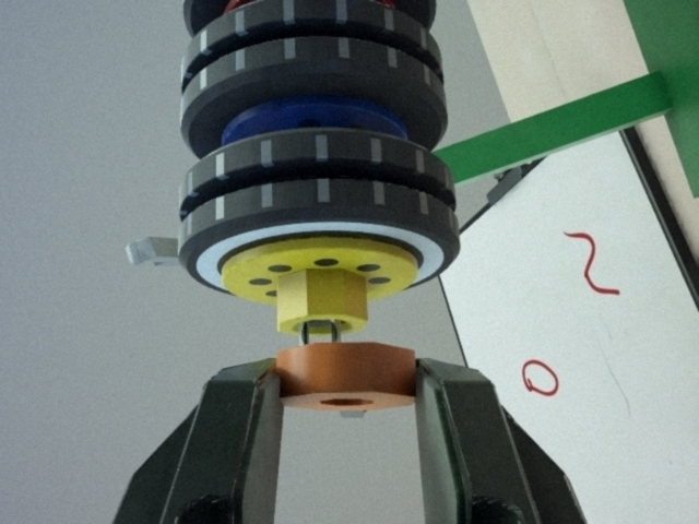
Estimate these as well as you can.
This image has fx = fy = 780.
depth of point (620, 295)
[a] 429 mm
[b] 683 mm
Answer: [a] 429 mm
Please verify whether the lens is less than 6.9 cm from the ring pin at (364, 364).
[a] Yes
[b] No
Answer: [b] No
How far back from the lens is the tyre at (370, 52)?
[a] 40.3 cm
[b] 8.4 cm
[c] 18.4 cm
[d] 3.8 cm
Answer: [c] 18.4 cm
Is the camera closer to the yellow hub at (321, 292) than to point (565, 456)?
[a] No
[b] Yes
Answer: [b] Yes
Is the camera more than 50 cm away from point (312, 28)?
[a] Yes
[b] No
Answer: [b] No
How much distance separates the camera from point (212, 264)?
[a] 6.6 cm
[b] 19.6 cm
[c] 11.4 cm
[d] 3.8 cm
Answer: [b] 19.6 cm
